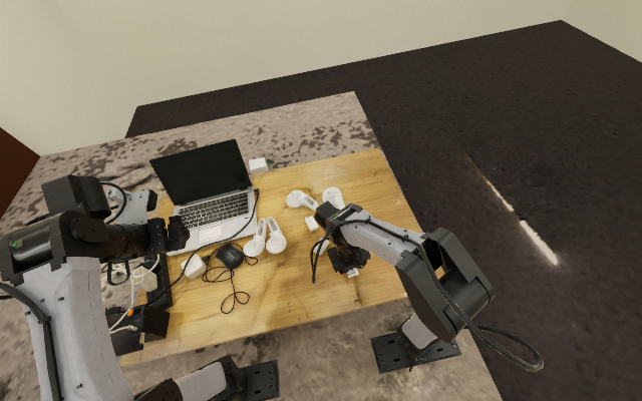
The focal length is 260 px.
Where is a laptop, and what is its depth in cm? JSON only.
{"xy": [194, 177], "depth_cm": 95.9}
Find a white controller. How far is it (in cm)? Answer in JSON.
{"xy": [300, 196], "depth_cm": 93.7}
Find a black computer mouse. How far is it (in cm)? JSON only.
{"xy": [234, 261], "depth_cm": 83.7}
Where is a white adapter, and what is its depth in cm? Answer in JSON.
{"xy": [148, 281], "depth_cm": 77.5}
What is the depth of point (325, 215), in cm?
61.5
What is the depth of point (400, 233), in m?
0.402
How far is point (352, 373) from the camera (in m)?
0.815
